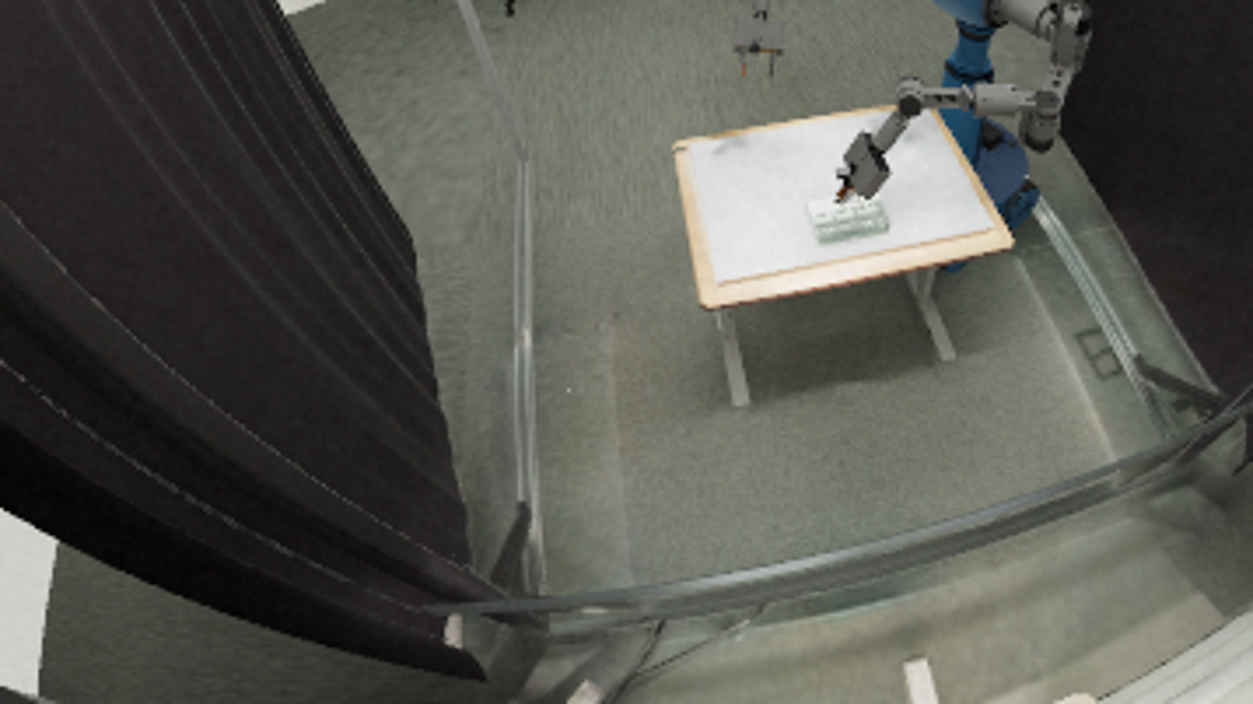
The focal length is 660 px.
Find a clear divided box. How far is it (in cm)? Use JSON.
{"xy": [831, 218], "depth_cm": 154.2}
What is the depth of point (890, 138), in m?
1.364
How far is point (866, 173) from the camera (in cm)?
140.2
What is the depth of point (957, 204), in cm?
159.1
